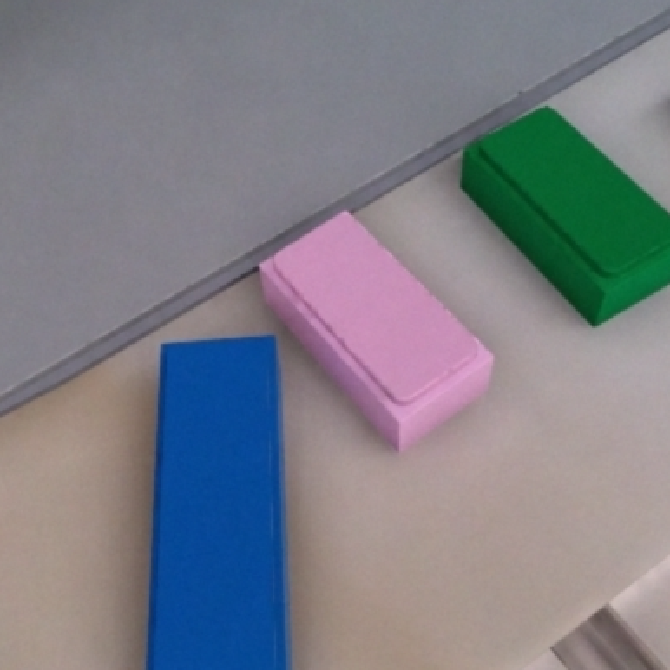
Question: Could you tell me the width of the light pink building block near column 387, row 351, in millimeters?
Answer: 18 millimetres

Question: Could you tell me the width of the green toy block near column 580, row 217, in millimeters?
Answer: 18 millimetres

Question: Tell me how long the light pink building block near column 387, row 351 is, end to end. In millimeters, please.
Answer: 33 millimetres

